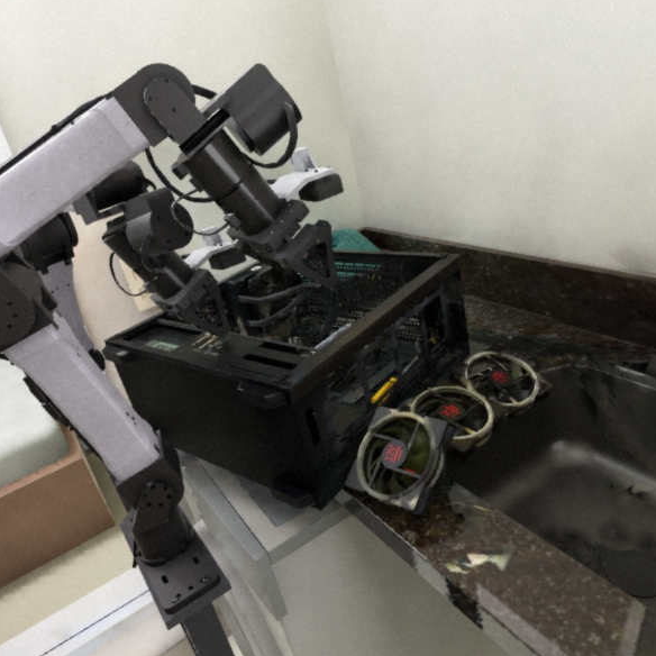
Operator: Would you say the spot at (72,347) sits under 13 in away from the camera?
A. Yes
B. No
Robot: B. No
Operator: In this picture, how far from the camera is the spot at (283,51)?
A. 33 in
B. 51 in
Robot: B. 51 in
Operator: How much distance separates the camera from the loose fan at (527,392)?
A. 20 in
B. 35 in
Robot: B. 35 in
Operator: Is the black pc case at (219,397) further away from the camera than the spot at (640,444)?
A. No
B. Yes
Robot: A. No
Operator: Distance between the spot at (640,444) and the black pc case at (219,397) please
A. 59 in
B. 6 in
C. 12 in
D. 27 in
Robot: D. 27 in
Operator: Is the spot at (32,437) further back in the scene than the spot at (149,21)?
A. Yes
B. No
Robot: A. Yes
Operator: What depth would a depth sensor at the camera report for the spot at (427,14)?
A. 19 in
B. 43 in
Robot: B. 43 in
